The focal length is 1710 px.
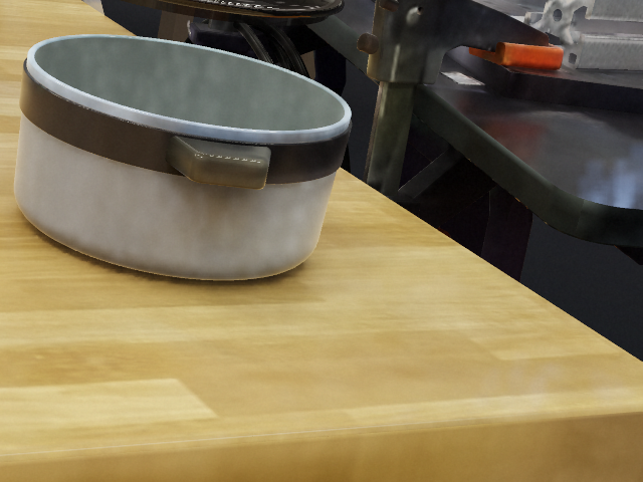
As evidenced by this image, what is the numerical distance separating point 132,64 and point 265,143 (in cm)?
12.1

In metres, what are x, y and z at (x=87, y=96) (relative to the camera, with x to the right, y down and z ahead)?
(-0.082, -0.050, 0.598)

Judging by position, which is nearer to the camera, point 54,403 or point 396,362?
point 54,403

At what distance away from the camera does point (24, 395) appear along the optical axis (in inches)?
19.82

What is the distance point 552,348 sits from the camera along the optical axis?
0.631 metres

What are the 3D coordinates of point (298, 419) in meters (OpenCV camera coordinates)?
(-0.007, 0.055, 0.527)

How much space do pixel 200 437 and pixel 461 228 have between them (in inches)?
19.90

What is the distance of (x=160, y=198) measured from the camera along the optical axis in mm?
601

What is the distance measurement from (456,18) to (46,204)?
0.897ft

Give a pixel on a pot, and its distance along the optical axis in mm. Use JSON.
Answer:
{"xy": [104, 139], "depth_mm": 597}

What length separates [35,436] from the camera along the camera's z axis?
0.480 metres

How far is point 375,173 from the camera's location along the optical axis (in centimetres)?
82.7

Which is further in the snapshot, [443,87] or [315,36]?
[315,36]

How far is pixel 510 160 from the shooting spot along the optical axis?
2.410 feet

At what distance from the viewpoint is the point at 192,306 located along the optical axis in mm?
598

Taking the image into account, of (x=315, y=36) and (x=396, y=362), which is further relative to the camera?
(x=315, y=36)

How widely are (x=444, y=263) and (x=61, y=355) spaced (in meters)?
0.212

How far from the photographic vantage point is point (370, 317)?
62.3 cm
